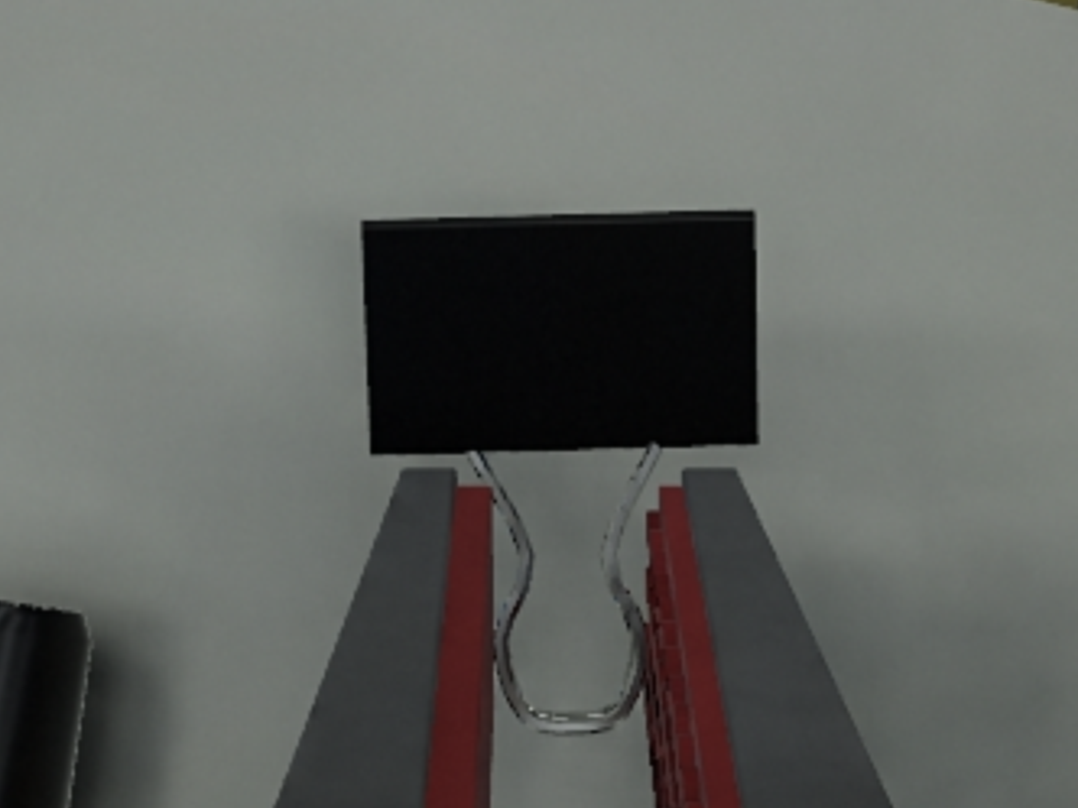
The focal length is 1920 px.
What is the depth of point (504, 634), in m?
0.16
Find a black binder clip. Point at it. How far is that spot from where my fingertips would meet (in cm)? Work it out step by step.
Where the fingertips would meet: at (569, 613), depth ≈ 16.1 cm
Black binder clip: at (465, 342), depth ≈ 16.7 cm
Ahead = object depth - fingertip depth = 16.7 - 16.1 = 0.6 cm
Right of the fingertips ≈ -0.9 cm
Down from the fingertips ≈ -2.2 cm
Straight-line distance = √(ahead² + right² + down²) = √(0.6² + (-0.9)² + (-2.2)²) = 2.5 cm
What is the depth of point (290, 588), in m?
0.23
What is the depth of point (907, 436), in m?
0.23
